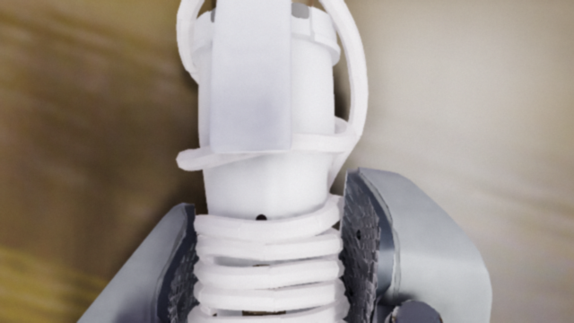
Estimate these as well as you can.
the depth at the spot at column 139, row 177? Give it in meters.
0.152

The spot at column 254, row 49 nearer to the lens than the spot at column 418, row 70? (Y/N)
Y

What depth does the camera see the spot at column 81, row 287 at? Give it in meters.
0.154

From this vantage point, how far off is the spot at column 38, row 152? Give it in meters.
0.154

